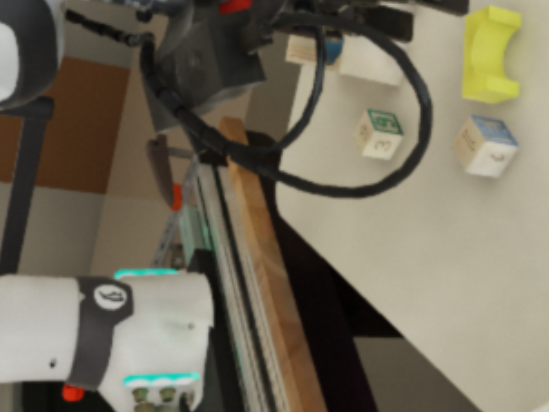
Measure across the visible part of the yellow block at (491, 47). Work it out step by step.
Actual size ≈ 6.8 cm
Edges: (490, 103), (493, 5)
Size in the image = √((493 − 490)² + (103 − 5)²) = 98 px
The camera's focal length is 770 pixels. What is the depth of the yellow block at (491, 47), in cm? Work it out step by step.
Depth = focal length × actual size ÷ size in the image = 770 × 6.8 ÷ 98 = 53.4 cm
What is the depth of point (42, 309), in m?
0.792
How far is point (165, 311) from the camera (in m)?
0.850
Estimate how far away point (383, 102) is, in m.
0.720
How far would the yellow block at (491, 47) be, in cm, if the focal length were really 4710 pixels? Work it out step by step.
Depth = focal length × actual size ÷ size in the image = 4710 × 6.8 ÷ 98 = 326.8 cm
